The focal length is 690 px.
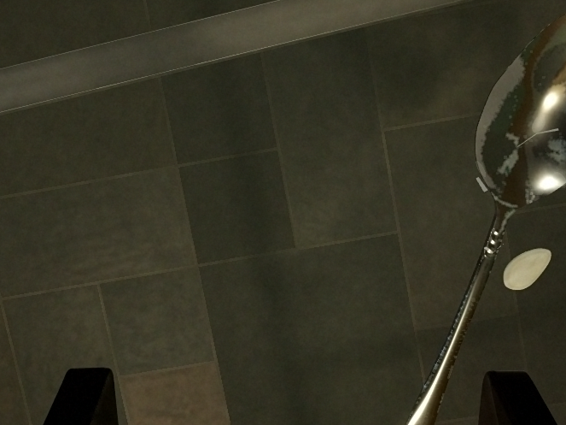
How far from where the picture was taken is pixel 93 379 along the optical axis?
113 millimetres

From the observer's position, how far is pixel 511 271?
25.7cm

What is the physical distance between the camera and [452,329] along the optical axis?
0.842 feet

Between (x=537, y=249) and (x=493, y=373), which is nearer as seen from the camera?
(x=493, y=373)

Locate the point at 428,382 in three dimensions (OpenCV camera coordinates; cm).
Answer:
(5.5, 6.4, 26.2)

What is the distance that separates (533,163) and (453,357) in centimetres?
7.7

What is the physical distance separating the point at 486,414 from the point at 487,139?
148mm

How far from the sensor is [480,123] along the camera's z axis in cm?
24.0

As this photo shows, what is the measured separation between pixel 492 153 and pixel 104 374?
0.177 m

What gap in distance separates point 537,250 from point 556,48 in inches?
2.92

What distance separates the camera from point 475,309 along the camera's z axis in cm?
25.4

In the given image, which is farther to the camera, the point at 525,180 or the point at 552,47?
the point at 525,180

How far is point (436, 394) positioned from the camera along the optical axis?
0.862 ft

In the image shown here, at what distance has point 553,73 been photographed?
0.237 meters

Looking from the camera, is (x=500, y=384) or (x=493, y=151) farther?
(x=493, y=151)

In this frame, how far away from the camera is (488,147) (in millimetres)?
247

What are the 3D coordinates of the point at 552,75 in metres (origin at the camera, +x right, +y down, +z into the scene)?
(0.094, -0.048, 0.238)
